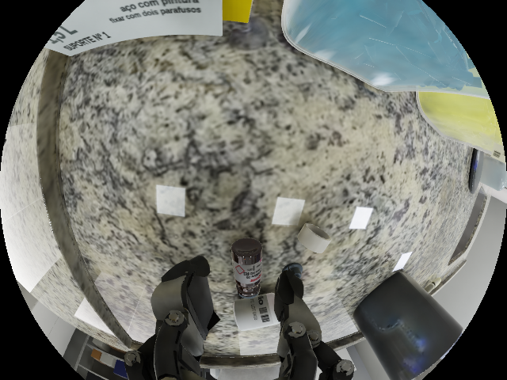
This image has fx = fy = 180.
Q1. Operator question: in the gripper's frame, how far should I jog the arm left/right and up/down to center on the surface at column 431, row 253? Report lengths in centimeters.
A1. right by 37.2 centimeters; down by 9.5 centimeters

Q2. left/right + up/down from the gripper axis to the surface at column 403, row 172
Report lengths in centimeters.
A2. right by 15.5 centimeters; up by 7.0 centimeters

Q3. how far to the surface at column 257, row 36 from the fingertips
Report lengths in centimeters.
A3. around 16.3 centimeters

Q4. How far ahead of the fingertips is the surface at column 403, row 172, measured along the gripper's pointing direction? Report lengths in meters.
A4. around 0.039 meters

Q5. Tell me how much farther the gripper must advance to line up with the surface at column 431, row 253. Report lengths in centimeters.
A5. around 6.7 centimeters

